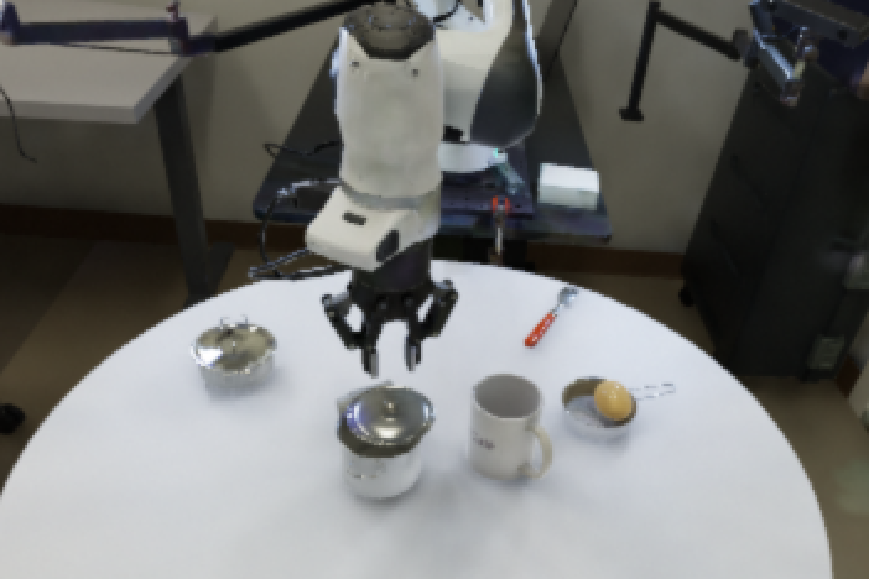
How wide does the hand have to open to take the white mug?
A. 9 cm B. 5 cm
A.
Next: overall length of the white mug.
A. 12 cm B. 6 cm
A.
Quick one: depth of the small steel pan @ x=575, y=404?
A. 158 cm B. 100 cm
B.
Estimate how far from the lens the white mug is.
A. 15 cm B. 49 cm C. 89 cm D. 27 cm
C.
